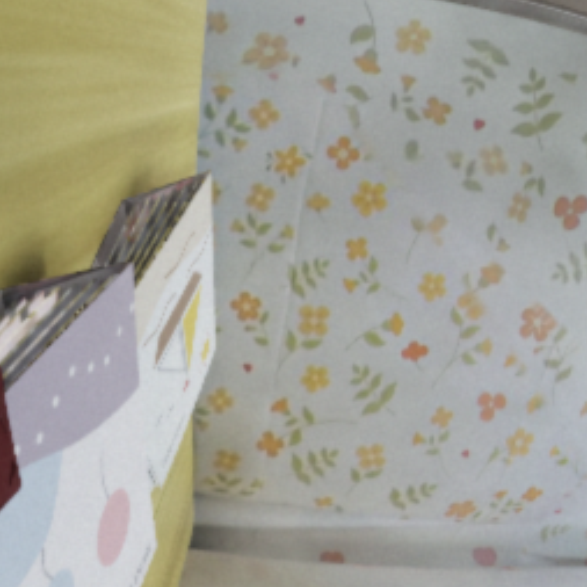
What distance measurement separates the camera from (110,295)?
7.16 inches

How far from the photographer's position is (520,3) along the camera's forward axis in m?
0.453

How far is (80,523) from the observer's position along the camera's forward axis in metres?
0.178

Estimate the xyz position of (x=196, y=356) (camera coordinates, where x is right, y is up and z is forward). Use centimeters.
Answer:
(-6.8, -4.3, 37.9)

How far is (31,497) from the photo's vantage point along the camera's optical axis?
0.145 metres

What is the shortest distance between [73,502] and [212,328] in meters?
0.246

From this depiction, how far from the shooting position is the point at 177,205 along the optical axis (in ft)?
0.979

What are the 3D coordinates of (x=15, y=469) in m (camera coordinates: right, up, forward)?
(-0.043, -0.027, 0.075)

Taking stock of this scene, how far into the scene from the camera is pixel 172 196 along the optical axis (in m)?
0.303

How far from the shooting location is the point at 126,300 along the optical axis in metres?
0.196

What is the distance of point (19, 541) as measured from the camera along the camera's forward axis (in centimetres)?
13.9

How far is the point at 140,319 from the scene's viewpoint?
0.866 feet

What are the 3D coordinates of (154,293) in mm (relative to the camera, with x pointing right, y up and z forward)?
(-70, 1, 273)

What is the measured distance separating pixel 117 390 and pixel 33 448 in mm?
56

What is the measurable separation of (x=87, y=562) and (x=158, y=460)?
0.156 meters
